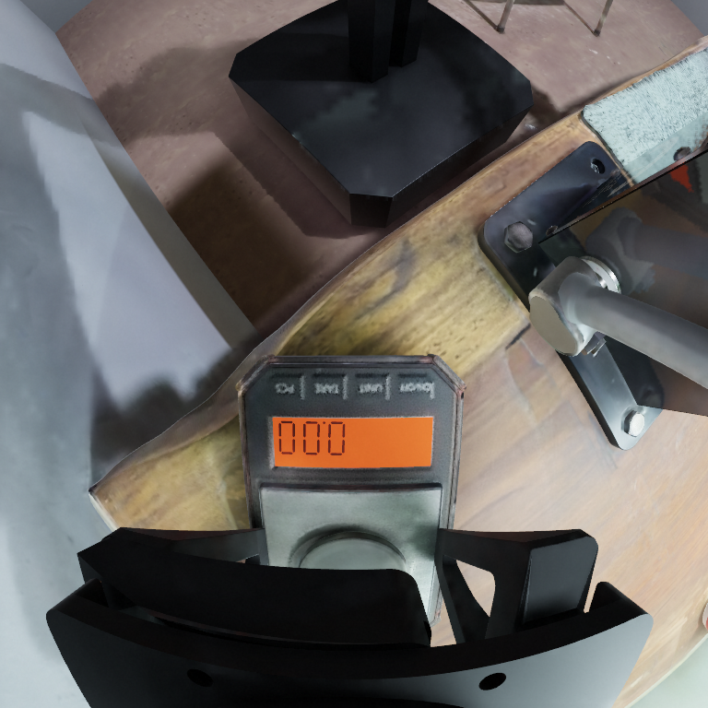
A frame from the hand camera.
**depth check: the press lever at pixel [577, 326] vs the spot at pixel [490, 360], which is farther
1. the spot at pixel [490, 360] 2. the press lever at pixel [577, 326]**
1

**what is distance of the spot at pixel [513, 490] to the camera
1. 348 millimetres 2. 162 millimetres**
2

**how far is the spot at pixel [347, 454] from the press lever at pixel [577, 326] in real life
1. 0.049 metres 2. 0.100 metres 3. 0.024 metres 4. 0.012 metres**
2

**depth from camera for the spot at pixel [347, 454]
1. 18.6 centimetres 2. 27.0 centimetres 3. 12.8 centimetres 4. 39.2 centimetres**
3

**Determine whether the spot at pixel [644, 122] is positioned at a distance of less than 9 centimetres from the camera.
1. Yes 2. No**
2

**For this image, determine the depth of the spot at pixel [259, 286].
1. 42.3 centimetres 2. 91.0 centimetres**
2

